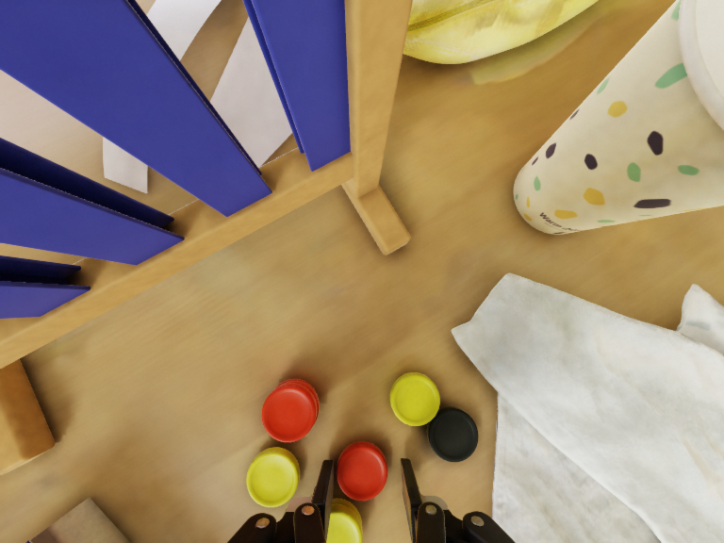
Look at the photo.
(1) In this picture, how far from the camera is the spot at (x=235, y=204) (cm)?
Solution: Looking through the camera, the spot at (x=235, y=204) is about 11 centimeters away.
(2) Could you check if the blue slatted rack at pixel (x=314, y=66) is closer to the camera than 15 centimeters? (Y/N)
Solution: Y
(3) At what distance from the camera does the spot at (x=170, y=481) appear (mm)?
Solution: The camera sees the spot at (x=170, y=481) at a depth of 158 millimeters.
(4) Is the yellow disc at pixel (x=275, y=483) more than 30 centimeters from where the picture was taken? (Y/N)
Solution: N
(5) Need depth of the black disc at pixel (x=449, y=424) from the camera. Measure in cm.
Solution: The z-distance from the camera to the black disc at pixel (x=449, y=424) is 16 centimeters.
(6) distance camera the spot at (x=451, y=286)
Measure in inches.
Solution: The spot at (x=451, y=286) appears at a camera distance of 7 inches.
